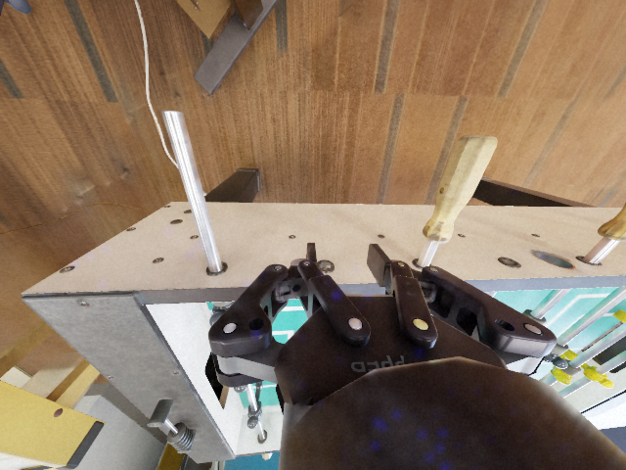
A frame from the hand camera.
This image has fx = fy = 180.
the foosball rod located at column 603, row 248 distance from viewpoint	11.5 inches
the spot at column 402, row 258 z distance from camera	11.5 inches
est. distance the spot at column 449, row 188 to the foosball rod located at column 603, row 248	12.6 inches
